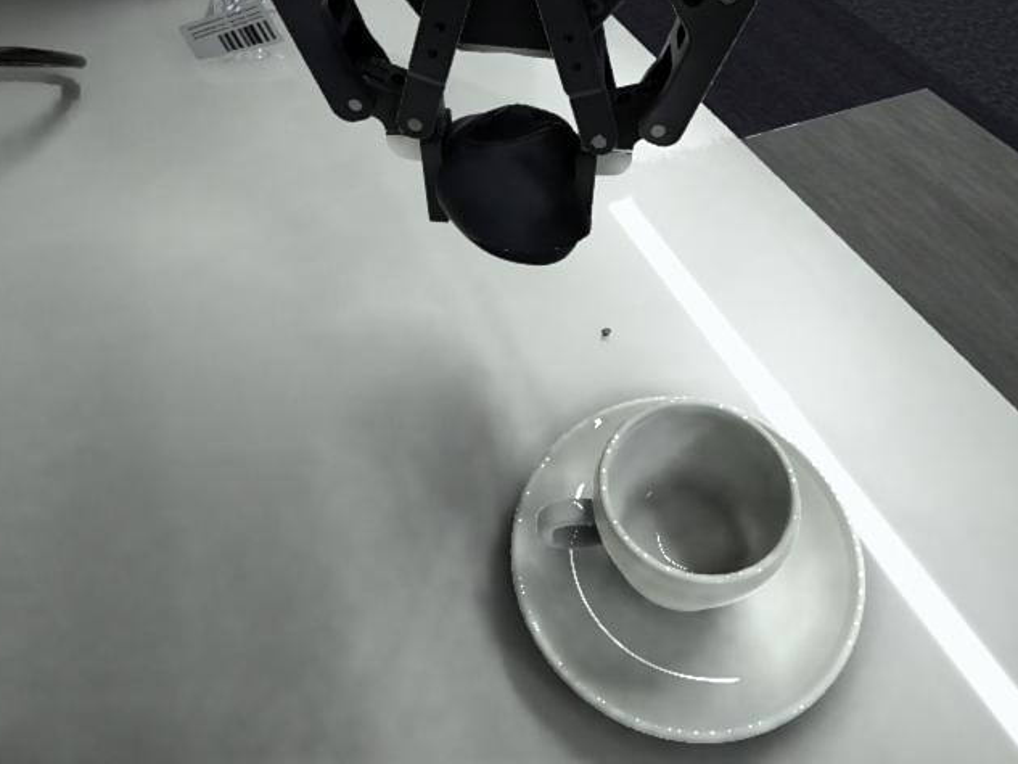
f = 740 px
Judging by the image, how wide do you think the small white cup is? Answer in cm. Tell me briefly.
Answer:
Something like 6.2cm.
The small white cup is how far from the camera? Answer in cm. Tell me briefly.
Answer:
That's 26.9cm.
